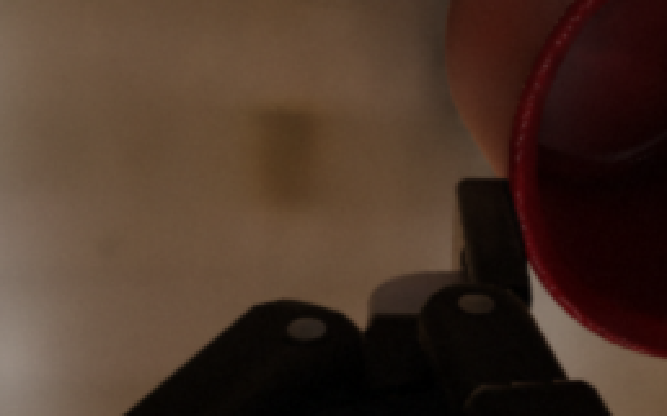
Looking at this photo, what's the depth of point column 518, row 290? Give it in inches. Digits only.
Answer: 5.1
Say the depth of point column 96, row 360. Give it in inches. Digits only.
Answer: 11.5
Range to point column 102, row 52? Give it in inches. Digits only.
Answer: 10.3
distance from camera to point column 614, row 195? Give it in inches. Digits only.
Answer: 10.8
